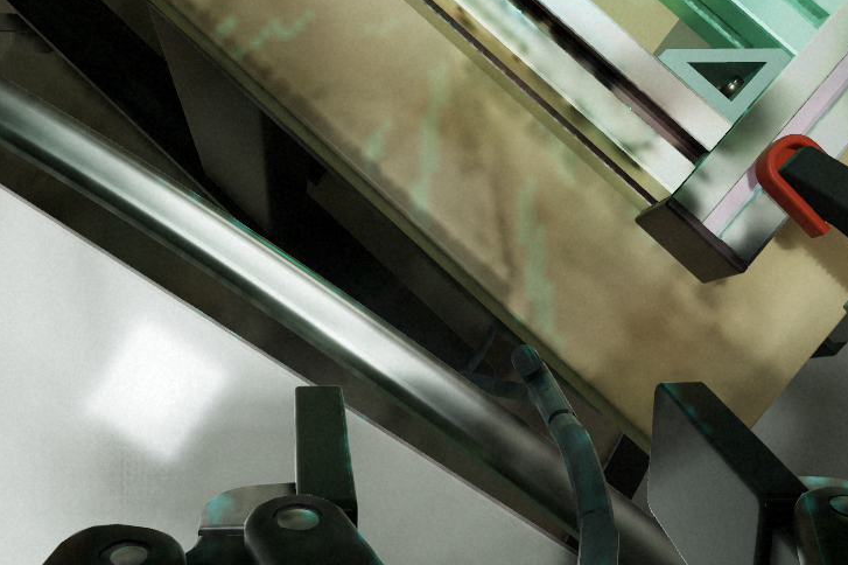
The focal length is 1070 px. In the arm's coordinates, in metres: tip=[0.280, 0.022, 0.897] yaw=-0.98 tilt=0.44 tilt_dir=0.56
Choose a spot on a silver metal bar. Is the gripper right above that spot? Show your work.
Silver metal bar: pixel (236, 243)
Where the gripper would land: (304, 421)
Gap right in the image ≈ -0.045 m
Gap up in the image ≈ 0.055 m
Image right, in the arm's axes = (cos(yaw), sin(yaw)) = (cos(-0.98), sin(-0.98)) = (0.557, -0.830)
Image up, in the arm's axes = (-sin(yaw), cos(yaw)) = (0.830, 0.557)
Move = gap right · image right + gap up · image up = -0.045 · (0.557, -0.830) + 0.055 · (0.830, 0.557) = (0.021, 0.068) m
New position = tip + move = (0.280, 0.022) + (0.021, 0.068) = (0.301, 0.090) m
Length of the move = √(0.021² + 0.068²) = 0.071 m
Lined up (within 0.02 m)? 0.071 ≥ 0.02, so no
